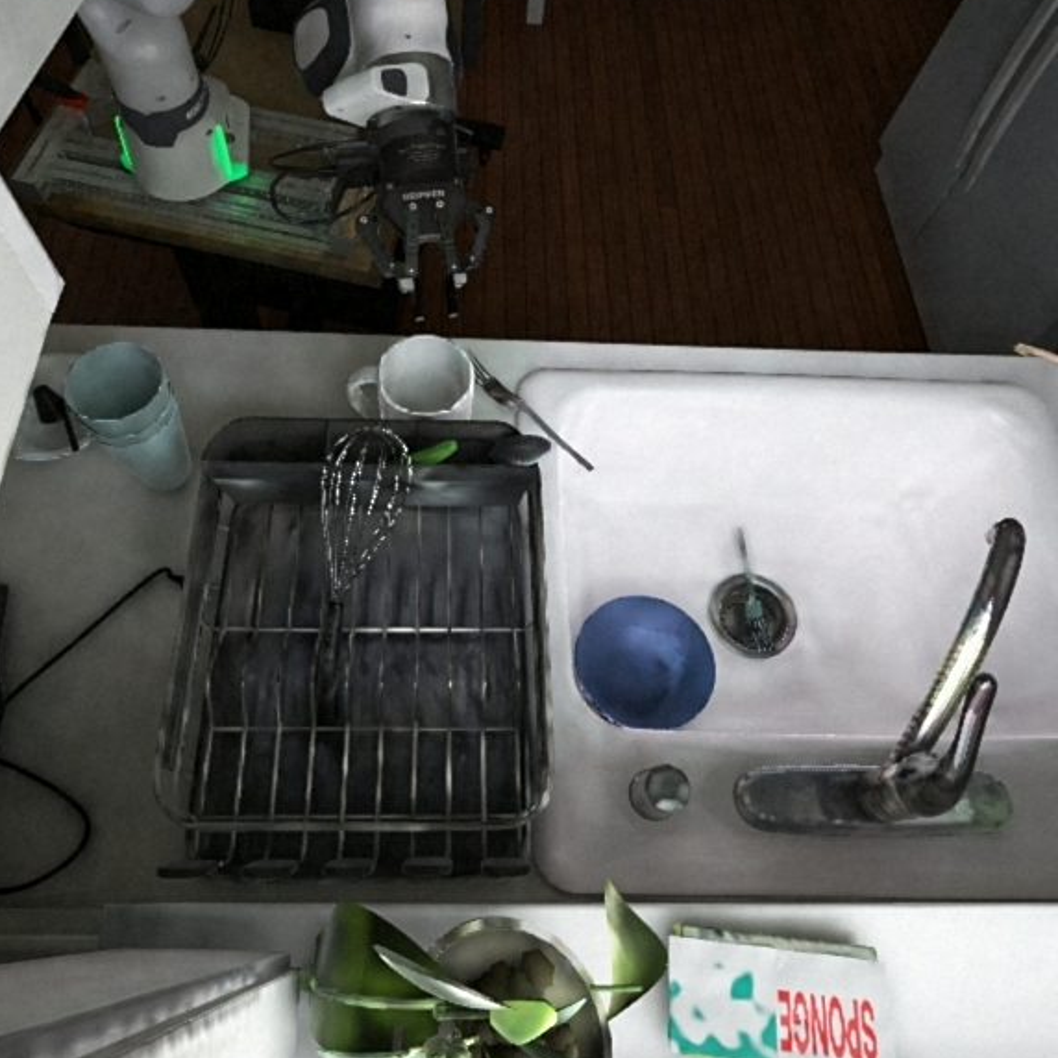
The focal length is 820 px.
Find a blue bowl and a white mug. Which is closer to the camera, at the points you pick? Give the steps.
Blue bowl: pixel (639, 637), depth ≈ 100.9 cm
White mug: pixel (418, 372), depth ≈ 86.8 cm
Depths: 86.8 < 100.9
Closer to the camera: white mug
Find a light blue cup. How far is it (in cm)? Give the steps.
Pixel: (119, 374)
Opposite edges: (84, 421), (153, 352)
Size in pixels = √((153 - 84)² + (421 - 352)²) = 98 px
True size ≈ 9.1 cm
Distance from the camera = focal length × true size / size in pixels = 820 × 9.1 / 98 = 76.1 cm
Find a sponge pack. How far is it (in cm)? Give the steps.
Pixel: (798, 992)
Opposite edges: (669, 988), (891, 1015)
Size in pixels = √((891 - 669)² + (1015 - 988)²) = 224 px
True size ≈ 11.9 cm
Distance from the camera = focal length × true size / size in pixels = 820 × 11.9 / 224 = 43.6 cm
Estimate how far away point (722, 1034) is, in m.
0.433
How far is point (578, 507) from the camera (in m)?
1.101
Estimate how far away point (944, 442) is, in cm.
102.1
